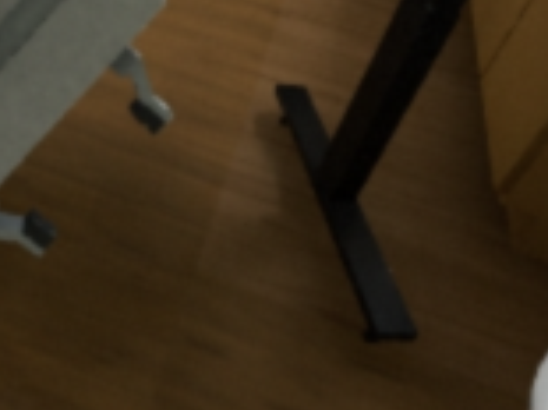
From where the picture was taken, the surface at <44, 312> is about 1.07 meters away.
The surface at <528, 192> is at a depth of 1.42 meters.
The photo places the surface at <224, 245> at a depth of 1.29 meters.
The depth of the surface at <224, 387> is 1.10 meters.
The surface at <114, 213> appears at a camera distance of 1.25 meters.
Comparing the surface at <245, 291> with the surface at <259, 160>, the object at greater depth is the surface at <259, 160>.
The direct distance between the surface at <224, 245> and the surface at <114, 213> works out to 0.21 meters.
